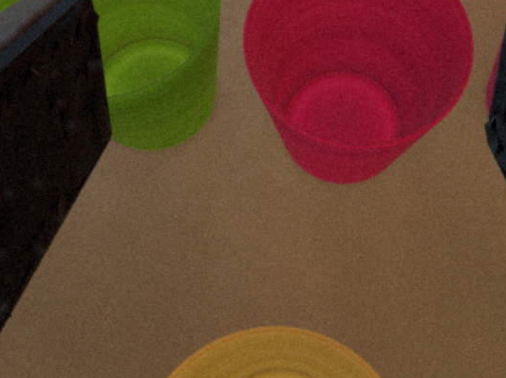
**How far should the hand move laterally to line up with the point at x=169, y=314?**
5.9 cm to the left

**lateral/vertical alignment correction for the pink plastic cup seen at x=362, y=75**
2.3 cm to the right and 7.8 cm down

**The pink plastic cup seen at x=362, y=75 — how far ahead of the fingertips along the approach axis?**
18.4 cm

**How far am I from the point at x=223, y=256, measured at the fingertips?**
18.7 cm

**Given the gripper's current pointing direction, how far ahead of the fingertips is the point at x=169, y=314?**
10.8 cm

**From the gripper's perspective, how far above or below its aim is the point at x=169, y=314?**
14.8 cm down

